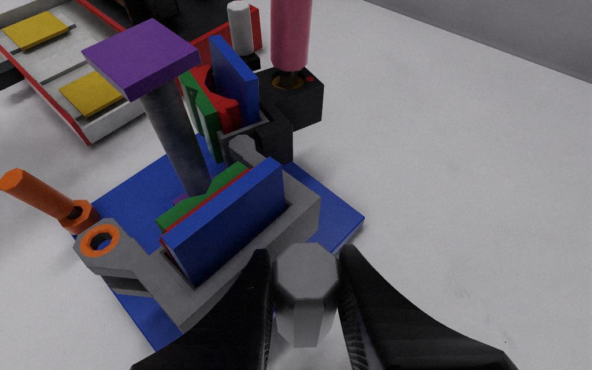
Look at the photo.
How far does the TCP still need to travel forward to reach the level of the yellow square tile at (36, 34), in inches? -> Roughly 11.0 in.
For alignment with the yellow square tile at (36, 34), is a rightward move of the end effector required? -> No
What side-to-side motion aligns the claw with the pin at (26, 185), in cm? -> Just about 14.6 cm to the left.
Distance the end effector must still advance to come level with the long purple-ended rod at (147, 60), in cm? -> 2.1 cm ahead.
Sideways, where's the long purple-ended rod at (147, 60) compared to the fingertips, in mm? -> 54 mm to the left, roughly.
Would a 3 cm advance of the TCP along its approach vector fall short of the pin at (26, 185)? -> Yes
